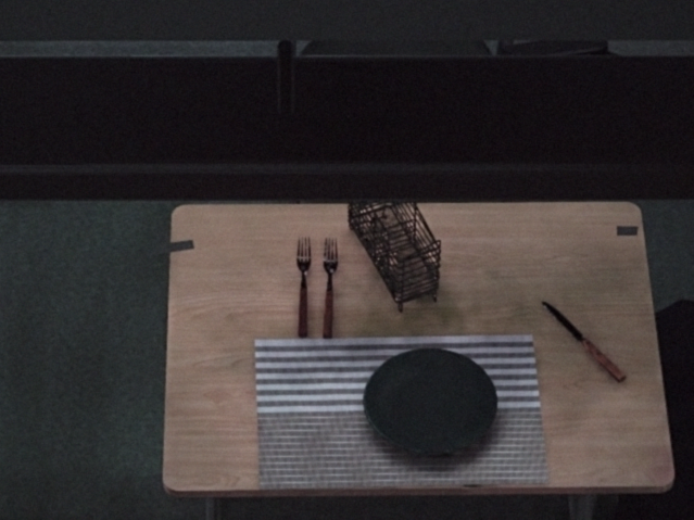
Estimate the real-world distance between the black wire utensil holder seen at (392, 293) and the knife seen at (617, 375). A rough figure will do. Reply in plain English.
Roughly 39 centimeters in a straight line.
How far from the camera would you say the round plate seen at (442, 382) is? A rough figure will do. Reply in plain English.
Roughly 412 centimeters.
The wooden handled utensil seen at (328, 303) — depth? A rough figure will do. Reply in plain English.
I'd estimate 422 centimeters.
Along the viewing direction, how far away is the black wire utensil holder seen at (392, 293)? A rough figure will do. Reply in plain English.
Roughly 421 centimeters.
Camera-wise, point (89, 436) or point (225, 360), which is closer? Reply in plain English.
It looks like point (225, 360) is nearer.
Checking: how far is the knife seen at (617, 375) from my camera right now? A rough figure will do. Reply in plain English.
Approximately 413 centimeters.
